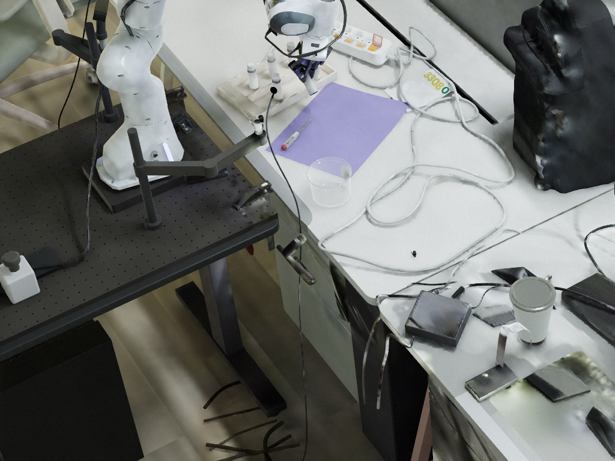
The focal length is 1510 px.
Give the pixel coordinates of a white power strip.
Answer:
(360,46)

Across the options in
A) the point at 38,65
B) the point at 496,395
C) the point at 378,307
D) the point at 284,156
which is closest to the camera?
the point at 496,395

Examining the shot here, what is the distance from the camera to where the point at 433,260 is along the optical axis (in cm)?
356.6

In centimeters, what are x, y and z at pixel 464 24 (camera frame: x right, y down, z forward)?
(43.9, -57.5, 420.8)

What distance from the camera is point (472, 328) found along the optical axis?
3.394 meters

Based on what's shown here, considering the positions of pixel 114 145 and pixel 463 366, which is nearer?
pixel 463 366

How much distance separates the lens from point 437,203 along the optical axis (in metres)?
3.707

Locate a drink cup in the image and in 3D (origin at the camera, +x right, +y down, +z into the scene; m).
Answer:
[535, 305], at (0.490, 0.161, 3.240)

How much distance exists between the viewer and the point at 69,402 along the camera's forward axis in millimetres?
3866

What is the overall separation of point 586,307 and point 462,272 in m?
0.314

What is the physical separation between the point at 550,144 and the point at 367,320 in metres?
0.616

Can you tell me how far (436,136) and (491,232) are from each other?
39.6 cm

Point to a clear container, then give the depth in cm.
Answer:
[337,188], 368.6 cm

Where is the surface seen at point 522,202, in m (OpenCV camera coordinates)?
(0.526, -0.068, 3.679)

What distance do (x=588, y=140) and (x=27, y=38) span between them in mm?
2087

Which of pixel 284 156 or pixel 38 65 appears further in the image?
pixel 38 65

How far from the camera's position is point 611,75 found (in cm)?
350.5

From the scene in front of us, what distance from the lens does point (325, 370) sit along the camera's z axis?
169.52 inches

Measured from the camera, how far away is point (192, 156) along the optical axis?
3877 millimetres

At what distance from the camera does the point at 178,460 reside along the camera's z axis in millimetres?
4122
